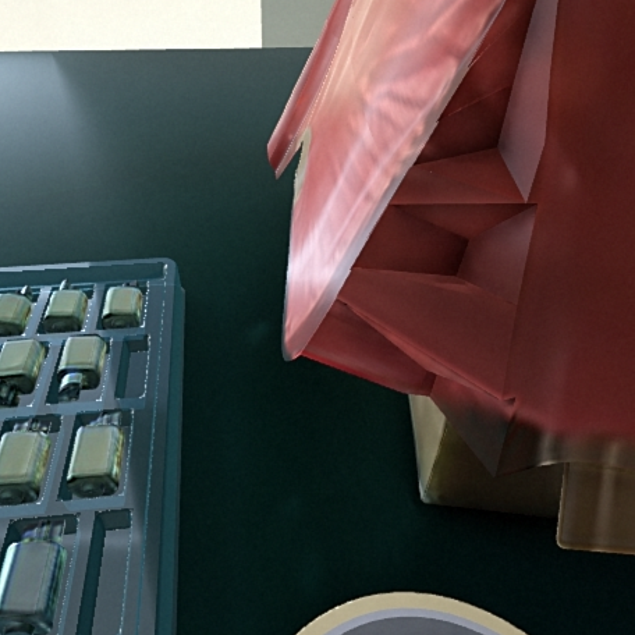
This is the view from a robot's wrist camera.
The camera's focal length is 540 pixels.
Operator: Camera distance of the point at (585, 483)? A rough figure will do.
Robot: 12 cm
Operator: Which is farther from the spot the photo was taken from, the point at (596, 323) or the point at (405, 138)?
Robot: the point at (405, 138)
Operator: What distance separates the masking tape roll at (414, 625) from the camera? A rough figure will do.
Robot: 14 cm
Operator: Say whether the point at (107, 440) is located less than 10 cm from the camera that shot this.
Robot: no
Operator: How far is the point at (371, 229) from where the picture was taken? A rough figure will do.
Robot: 14 cm
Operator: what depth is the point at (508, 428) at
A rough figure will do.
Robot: 12 cm
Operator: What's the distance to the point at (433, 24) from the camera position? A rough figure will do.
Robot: 13 cm
